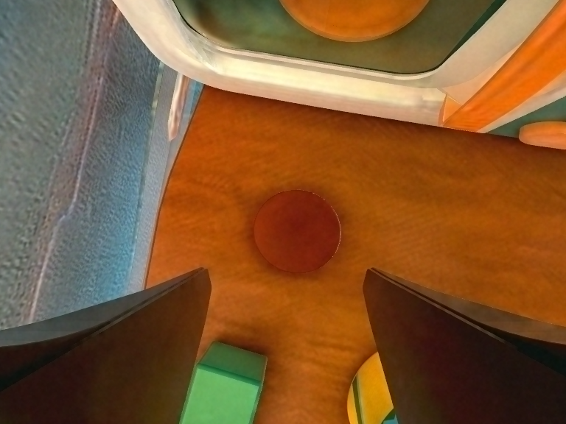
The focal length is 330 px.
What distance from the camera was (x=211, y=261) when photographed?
177 millimetres

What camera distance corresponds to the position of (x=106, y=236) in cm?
35.2

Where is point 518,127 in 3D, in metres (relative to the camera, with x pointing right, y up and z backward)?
(0.109, 0.039, -0.155)

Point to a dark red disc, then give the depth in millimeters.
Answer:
(306, 218), 160 millimeters

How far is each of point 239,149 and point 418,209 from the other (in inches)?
3.94

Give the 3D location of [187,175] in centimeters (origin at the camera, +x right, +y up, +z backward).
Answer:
(-5.1, 2.0, -17.9)

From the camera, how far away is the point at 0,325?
10.20 inches

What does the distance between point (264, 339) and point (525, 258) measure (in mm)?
142

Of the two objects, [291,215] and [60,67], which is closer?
[291,215]

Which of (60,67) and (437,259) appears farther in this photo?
(60,67)

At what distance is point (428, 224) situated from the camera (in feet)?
0.574

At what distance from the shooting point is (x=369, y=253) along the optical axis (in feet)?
0.574

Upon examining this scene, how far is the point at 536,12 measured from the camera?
93 mm

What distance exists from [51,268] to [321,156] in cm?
26.5

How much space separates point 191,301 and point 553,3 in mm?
128

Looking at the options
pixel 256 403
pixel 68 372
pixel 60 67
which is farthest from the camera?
pixel 60 67

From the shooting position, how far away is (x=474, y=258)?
0.174 m

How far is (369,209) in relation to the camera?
176mm
